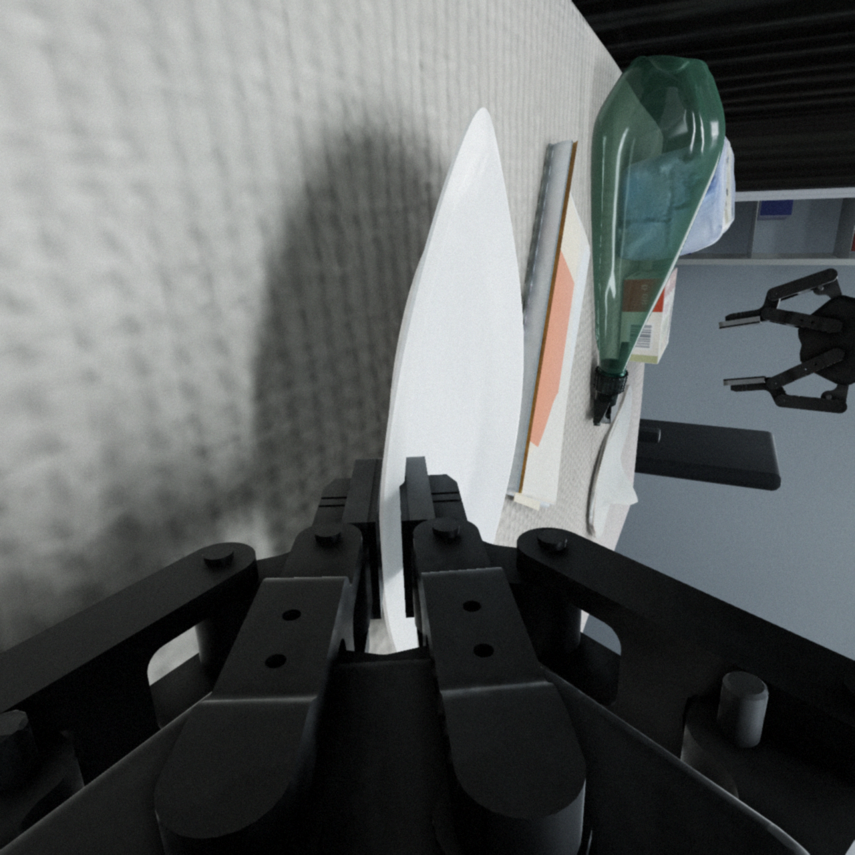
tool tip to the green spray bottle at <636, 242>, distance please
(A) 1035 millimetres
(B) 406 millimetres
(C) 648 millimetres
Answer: B
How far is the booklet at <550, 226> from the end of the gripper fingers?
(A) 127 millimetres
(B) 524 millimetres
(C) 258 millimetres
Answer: C
